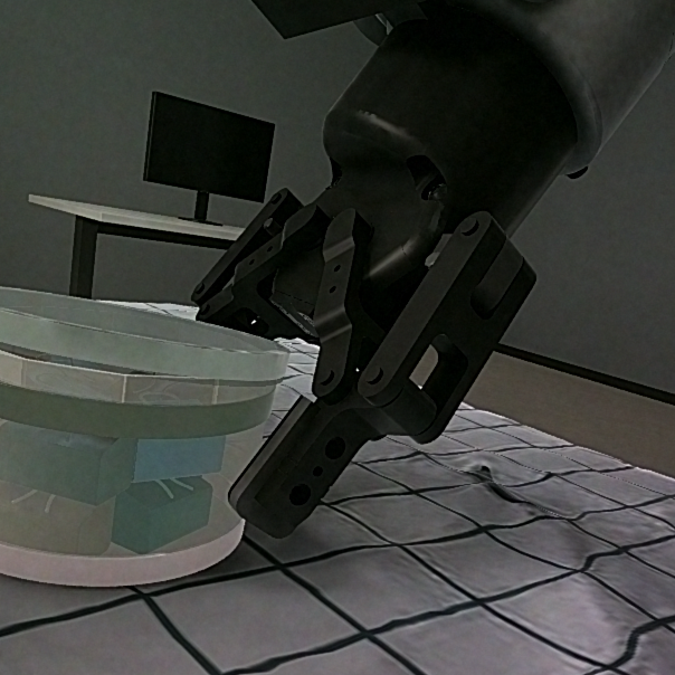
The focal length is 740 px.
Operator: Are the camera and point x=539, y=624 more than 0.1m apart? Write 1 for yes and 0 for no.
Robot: 1
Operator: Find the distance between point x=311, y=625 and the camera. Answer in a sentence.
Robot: The depth is 0.190m.
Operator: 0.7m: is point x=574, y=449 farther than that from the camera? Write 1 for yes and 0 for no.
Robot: 0
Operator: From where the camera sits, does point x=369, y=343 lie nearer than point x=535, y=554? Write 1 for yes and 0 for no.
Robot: 1
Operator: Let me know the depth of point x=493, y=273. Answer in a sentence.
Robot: That's 0.200m.
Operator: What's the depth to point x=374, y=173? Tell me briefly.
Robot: Roughly 0.255m.
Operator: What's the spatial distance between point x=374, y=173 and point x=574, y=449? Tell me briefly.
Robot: Looks like 0.254m.
